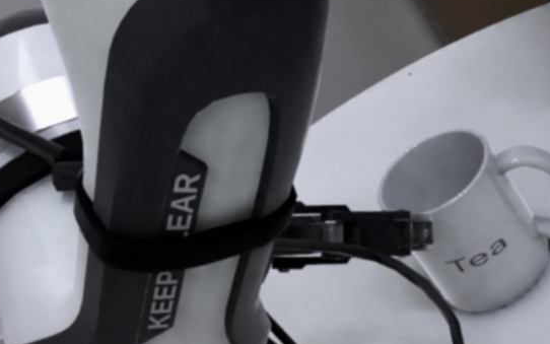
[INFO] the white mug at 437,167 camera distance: 0.80 m.
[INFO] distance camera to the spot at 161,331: 0.39 m.
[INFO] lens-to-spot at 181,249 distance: 0.34 m.
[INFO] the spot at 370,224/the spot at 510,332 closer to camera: The spot at 370,224.
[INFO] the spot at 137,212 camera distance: 0.33 m.
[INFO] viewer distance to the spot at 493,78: 0.97 m.
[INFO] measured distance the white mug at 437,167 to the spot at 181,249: 0.48 m.
